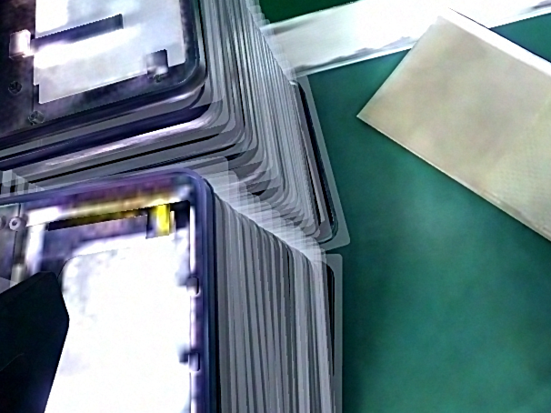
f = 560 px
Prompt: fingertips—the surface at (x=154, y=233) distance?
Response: 0.090 m.

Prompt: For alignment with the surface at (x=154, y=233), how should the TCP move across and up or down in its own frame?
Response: 0.054 m to the left, 0.035 m down.

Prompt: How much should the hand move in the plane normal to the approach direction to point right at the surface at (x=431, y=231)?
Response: 0.069 m to the right, 0.138 m down.

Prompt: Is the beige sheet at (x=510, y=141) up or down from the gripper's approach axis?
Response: Down.

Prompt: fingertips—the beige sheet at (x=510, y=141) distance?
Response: 0.274 m.

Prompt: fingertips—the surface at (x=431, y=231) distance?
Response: 0.244 m.

